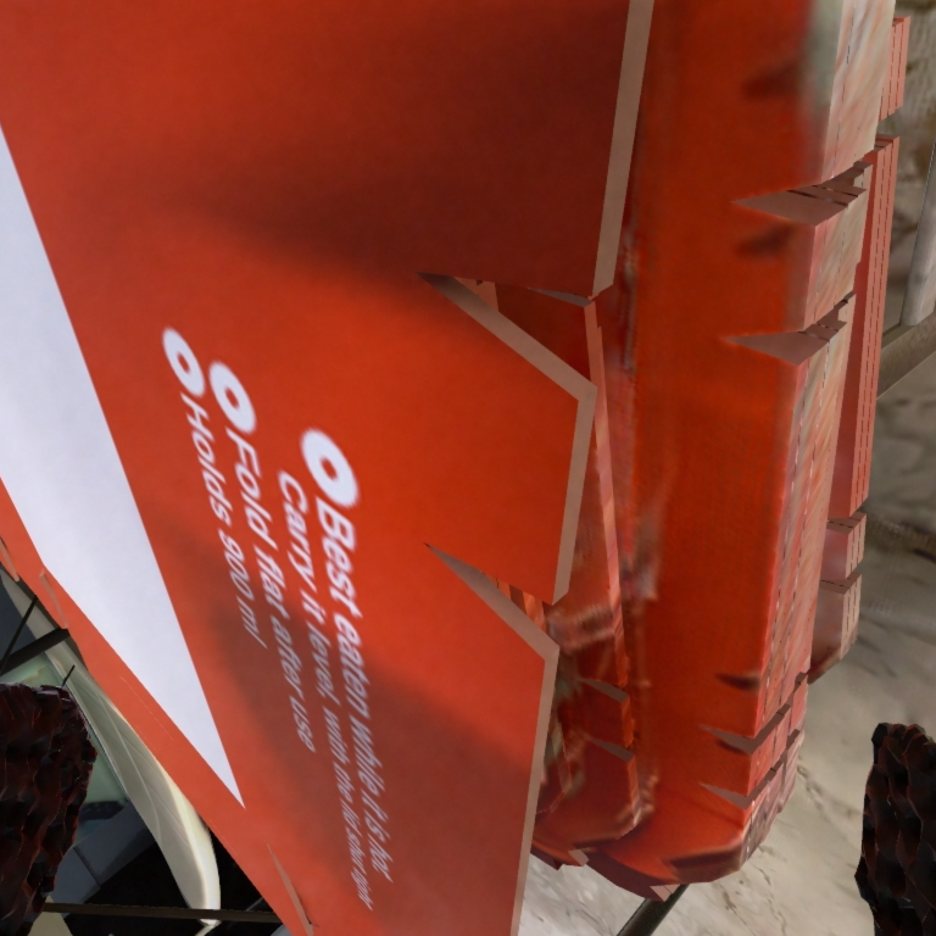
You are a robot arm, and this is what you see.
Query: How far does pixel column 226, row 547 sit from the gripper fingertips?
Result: 1.4 in
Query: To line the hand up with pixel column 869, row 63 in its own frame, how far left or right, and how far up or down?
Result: right by 2.0 in, up by 2.8 in
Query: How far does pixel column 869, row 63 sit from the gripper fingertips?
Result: 4.0 in
